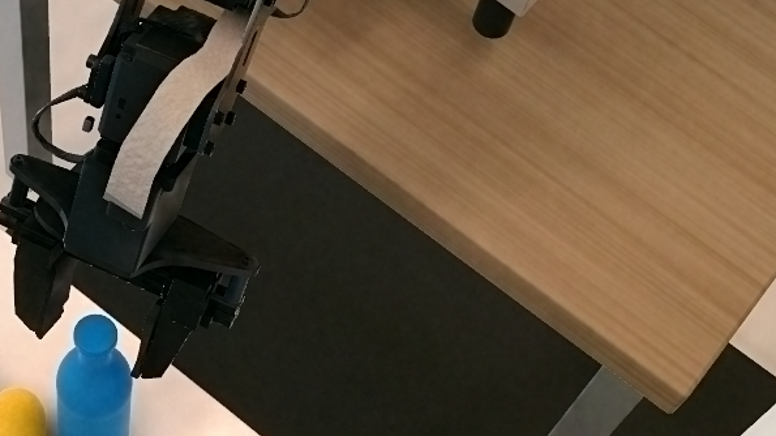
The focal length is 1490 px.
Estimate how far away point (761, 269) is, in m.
0.646
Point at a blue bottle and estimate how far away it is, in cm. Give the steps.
Pixel: (99, 430)
Edges: (56, 389), (131, 389)
Apparent size = 131 - 56 = 75 px
Actual size ~ 3.1 cm
Depth = focal length * actual size / apparent size = 1490 * 3.1 / 75 = 61.6 cm
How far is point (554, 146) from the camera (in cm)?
66.1
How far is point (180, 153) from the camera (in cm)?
49.9
